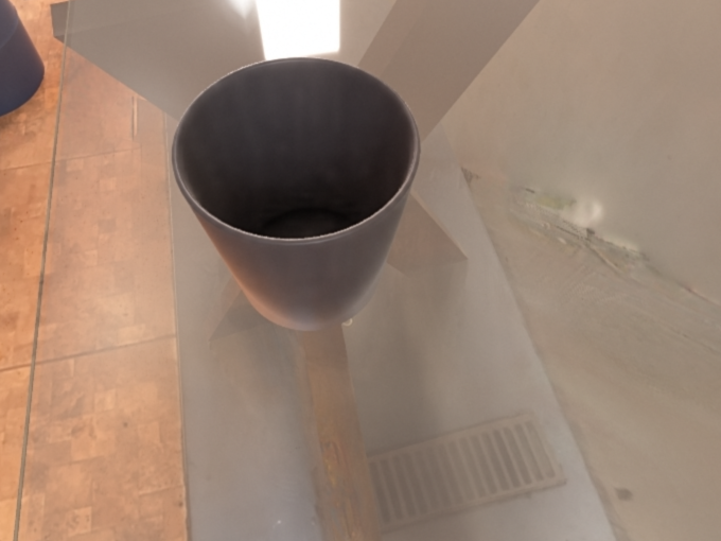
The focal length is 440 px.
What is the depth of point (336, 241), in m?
0.135
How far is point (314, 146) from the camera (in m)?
0.206
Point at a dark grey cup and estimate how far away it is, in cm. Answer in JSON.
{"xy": [300, 141], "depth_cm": 20.3}
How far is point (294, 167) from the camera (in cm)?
21.6
